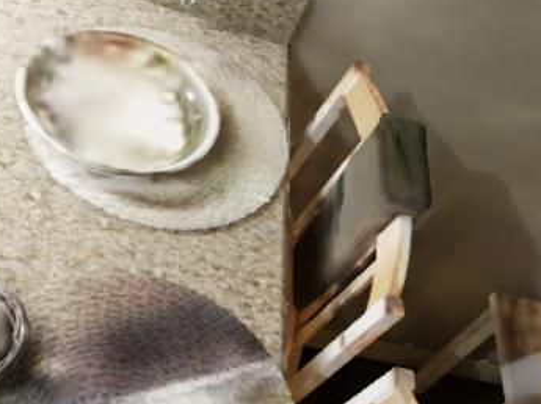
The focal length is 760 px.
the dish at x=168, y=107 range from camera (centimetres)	109.5
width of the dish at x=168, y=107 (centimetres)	27.4
